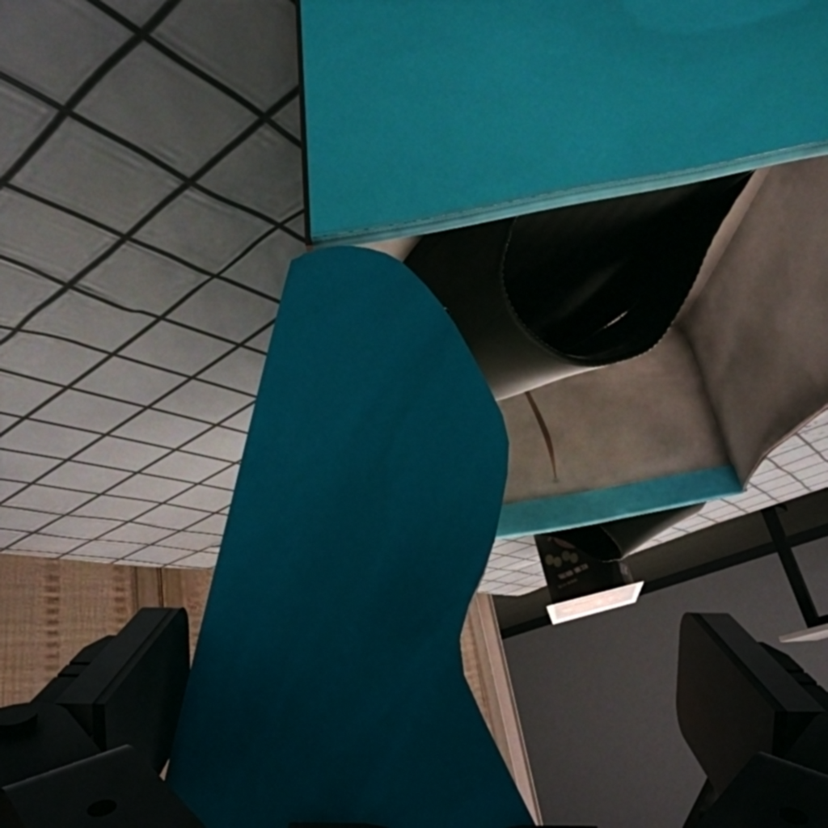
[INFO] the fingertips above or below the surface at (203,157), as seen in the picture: below
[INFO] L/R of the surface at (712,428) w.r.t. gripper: right
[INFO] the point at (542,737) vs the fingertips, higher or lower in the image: lower
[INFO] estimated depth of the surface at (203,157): 28 centimetres
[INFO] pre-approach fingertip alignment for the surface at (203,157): 8 centimetres left, then 11 centimetres up
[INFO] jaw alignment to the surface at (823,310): 16 centimetres right, then 6 centimetres up
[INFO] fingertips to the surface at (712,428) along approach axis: 30 centimetres
